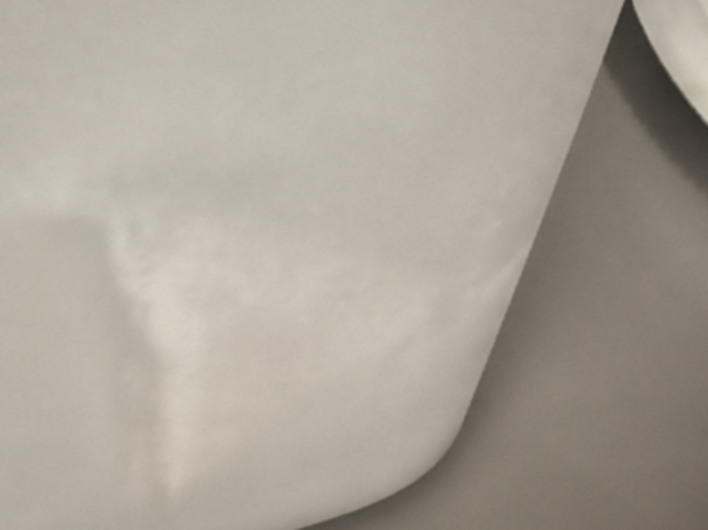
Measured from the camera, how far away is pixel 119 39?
9.0 cm

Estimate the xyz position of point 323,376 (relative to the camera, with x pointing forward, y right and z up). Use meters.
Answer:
(0.147, -0.004, -0.015)

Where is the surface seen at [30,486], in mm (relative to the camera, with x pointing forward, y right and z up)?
(134, -41, -28)

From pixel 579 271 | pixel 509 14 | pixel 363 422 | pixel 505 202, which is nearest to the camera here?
pixel 509 14

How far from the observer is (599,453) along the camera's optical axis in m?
0.202

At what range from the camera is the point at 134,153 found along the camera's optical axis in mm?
101

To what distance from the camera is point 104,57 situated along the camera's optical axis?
0.298 ft

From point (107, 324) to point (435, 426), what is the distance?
0.075 m

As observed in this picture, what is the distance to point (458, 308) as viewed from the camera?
15.0 cm

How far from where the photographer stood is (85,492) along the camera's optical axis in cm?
14.3

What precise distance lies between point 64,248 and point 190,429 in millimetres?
45

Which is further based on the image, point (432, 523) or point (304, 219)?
point (432, 523)

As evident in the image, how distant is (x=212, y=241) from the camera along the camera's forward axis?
0.115 m

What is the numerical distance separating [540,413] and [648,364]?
27mm

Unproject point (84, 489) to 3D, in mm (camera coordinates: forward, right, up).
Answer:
(142, -36, -30)

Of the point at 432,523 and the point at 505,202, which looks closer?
the point at 505,202

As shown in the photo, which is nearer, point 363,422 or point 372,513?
point 363,422

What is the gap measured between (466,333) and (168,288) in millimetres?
55

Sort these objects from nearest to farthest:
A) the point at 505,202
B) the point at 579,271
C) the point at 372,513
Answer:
the point at 505,202, the point at 372,513, the point at 579,271

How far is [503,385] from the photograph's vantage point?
209mm

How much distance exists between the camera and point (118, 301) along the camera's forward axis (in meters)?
0.116

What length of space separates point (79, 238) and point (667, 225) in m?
0.168
